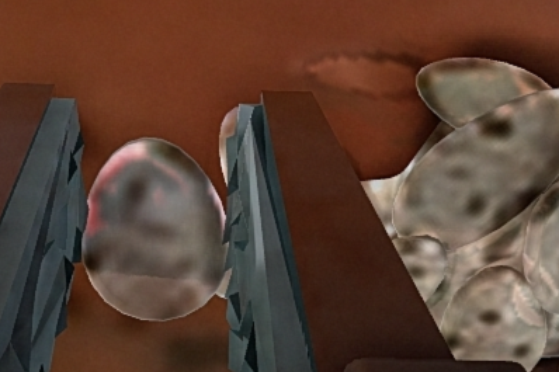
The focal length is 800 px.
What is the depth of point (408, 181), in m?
0.100
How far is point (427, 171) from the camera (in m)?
0.099
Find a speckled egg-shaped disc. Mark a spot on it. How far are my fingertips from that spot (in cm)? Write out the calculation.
Where the fingertips would meet: at (157, 173), depth ≈ 7.2 cm
Speckled egg-shaped disc: at (146, 186), depth ≈ 7.1 cm
Ahead = object depth − fingertip depth = 7.1 − 7.2 = -0.1 cm
Right of the fingertips ≈ -0.1 cm
Down from the fingertips ≈ 0.1 cm
Total distance = √(ahead² + right² + down²) = √((-0.1)² + (-0.1)² + 0.1²) = 0.2 cm
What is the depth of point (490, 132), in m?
0.098
